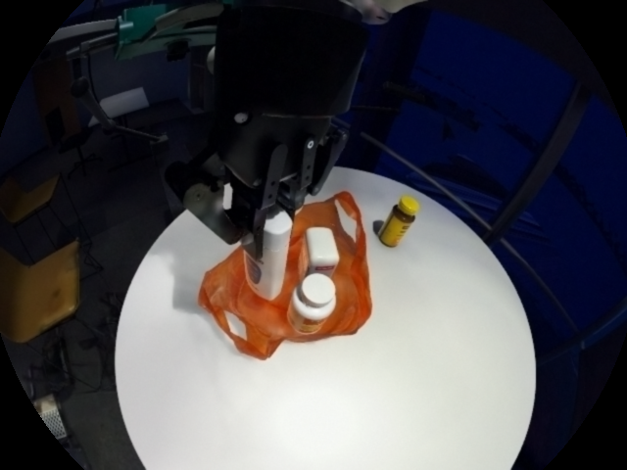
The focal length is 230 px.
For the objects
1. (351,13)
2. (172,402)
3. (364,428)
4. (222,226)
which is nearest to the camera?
(351,13)

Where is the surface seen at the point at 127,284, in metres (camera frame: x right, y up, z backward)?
(-1.332, -0.355, -1.214)

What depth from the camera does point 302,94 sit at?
78 mm

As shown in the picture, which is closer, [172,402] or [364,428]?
[172,402]

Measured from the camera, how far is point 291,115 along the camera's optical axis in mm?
83

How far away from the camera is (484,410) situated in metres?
0.234

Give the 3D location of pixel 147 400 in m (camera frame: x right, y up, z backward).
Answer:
(-0.220, -0.220, -0.183)

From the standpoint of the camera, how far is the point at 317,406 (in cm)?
23.7

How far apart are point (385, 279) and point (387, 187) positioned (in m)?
0.320

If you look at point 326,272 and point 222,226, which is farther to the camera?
point 326,272

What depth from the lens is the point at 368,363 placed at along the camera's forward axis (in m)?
0.290

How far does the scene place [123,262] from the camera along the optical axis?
4.292 feet

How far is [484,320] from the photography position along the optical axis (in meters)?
0.369

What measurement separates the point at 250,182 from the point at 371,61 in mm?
1281

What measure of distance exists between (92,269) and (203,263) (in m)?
1.792

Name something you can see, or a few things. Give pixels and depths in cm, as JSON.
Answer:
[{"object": "yellow chair", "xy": [64, 288], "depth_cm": 47.3}, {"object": "brown bottle", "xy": [395, 223], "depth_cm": 41.2}, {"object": "white shampoo bottle", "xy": [267, 267], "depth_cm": 19.8}]

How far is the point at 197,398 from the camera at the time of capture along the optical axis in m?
0.211

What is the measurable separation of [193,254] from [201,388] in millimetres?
222
